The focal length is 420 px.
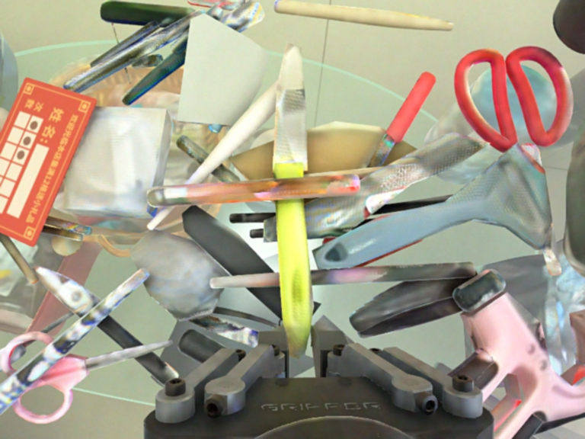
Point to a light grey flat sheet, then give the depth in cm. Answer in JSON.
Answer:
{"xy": [204, 97], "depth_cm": 26.5}

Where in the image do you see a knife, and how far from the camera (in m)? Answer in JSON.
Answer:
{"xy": [290, 254], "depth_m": 0.228}

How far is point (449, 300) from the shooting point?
251mm

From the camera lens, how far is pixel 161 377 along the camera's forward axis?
23.7 cm

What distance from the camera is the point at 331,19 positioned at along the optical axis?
0.943ft

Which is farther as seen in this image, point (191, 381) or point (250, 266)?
point (250, 266)

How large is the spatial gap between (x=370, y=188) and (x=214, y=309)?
115 mm

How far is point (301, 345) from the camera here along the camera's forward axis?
217 millimetres

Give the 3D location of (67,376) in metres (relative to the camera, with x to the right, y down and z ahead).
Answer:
(-0.124, 0.086, 0.234)

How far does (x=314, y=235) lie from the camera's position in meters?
0.245

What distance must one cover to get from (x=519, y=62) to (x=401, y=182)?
4.87 inches

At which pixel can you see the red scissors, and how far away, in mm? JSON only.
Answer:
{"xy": [532, 129], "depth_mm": 276}

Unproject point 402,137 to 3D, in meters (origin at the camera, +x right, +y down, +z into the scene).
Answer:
(0.070, -0.052, 0.269)

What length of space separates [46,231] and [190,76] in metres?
0.126

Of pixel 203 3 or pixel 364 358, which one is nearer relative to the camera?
pixel 364 358

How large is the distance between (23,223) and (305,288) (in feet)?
0.527

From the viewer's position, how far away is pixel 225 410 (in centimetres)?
11.1

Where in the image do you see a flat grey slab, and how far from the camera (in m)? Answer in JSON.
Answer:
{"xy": [180, 295], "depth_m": 0.241}

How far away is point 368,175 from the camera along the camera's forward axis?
25.1cm

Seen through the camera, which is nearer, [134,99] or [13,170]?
[13,170]

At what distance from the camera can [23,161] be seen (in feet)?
0.798
